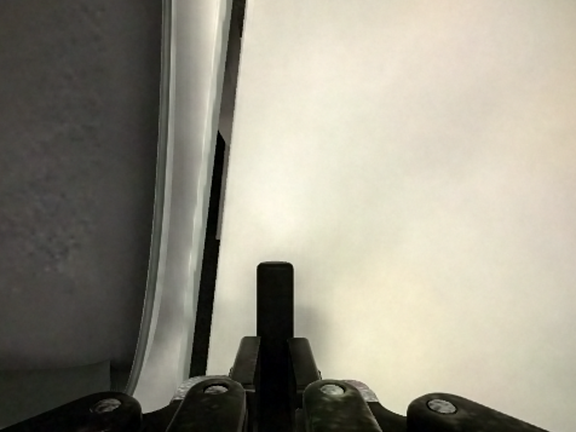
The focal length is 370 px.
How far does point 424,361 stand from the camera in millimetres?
147

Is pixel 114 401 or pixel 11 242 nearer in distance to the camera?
pixel 114 401

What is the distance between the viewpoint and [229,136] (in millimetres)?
785

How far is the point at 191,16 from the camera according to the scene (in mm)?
146

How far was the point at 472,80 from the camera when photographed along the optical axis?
5.92 inches

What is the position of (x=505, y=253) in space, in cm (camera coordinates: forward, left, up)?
(15.0, -8.7, -1.5)

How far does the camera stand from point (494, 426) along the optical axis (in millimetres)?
61

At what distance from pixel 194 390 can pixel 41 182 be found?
0.376 ft

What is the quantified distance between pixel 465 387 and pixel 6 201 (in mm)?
195

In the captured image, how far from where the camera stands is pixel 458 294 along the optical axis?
0.148 m

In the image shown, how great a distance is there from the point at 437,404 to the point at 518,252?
0.107 meters

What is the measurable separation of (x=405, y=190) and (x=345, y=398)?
0.098m

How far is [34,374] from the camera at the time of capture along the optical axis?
0.446 feet

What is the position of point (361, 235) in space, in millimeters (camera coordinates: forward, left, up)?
(147, -29, -8)

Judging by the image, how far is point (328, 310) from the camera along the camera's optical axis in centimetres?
14.6

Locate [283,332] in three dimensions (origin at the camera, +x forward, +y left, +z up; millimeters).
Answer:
(111, 1, -36)

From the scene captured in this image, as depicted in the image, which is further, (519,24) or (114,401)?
(519,24)

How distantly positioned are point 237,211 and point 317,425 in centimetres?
9.6

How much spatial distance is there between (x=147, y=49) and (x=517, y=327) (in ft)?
0.602

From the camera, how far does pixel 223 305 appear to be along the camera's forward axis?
14.4 cm

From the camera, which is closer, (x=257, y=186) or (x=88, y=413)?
(x=88, y=413)
